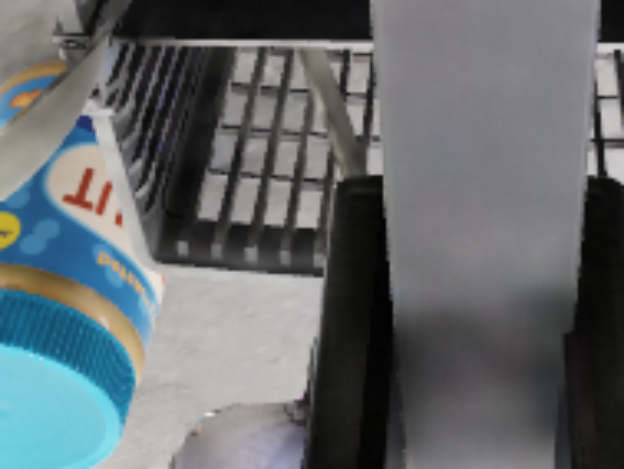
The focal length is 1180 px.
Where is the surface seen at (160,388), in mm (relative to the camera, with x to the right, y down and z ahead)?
(-69, 71, 572)

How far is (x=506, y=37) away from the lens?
83mm

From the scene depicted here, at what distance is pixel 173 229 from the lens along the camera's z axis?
0.269 metres

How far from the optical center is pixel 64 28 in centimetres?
21.5

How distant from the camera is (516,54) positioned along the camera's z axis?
0.084 m

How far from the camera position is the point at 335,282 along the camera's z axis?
0.113m

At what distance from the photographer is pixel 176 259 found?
264 millimetres

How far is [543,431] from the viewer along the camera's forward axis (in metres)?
0.118

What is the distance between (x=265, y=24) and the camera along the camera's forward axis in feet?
0.742

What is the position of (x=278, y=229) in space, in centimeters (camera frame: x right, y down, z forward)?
(-0.7, -0.1, 26.9)

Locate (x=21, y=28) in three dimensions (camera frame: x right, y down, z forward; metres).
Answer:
(-0.099, -0.071, 0.419)

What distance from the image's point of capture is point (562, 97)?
0.086 metres
